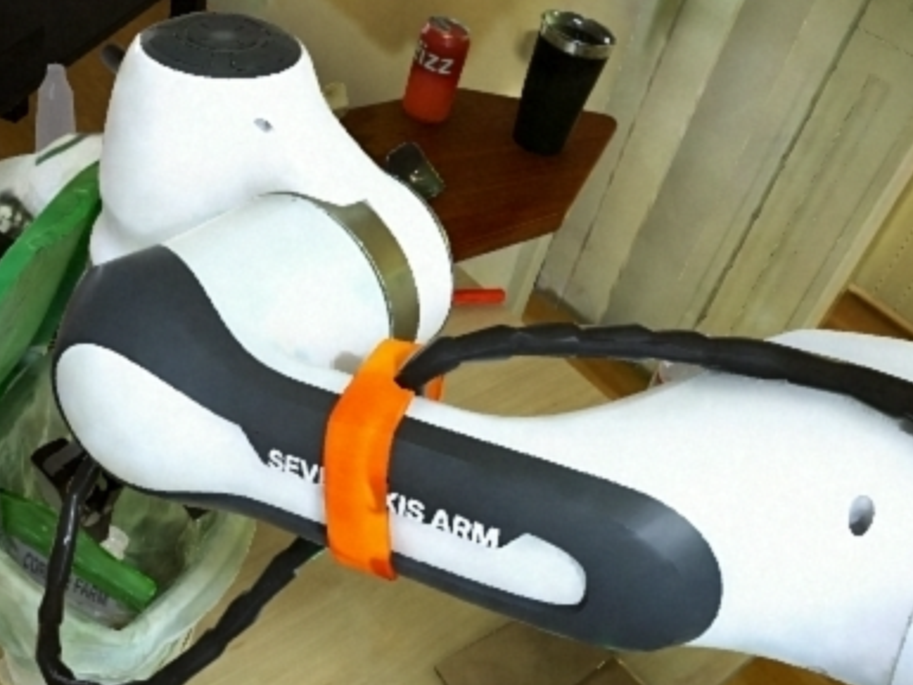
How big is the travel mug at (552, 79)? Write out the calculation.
Real size ≈ 19.1 cm
Opposite edges: (519, 146), (585, 16)
Size in pixels = sqrt((585 - 519)^2 + (146 - 16)^2) = 146 px
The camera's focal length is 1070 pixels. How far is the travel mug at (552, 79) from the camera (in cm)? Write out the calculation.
Depth = focal length * real size / size in pixels = 1070 * 19.1 / 146 = 140.0 cm
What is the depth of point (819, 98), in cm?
221.1
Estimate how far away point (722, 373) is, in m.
0.336
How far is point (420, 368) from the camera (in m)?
0.343
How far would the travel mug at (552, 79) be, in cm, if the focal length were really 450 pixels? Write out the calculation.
Depth = focal length * real size / size in pixels = 450 * 19.1 / 146 = 58.9 cm
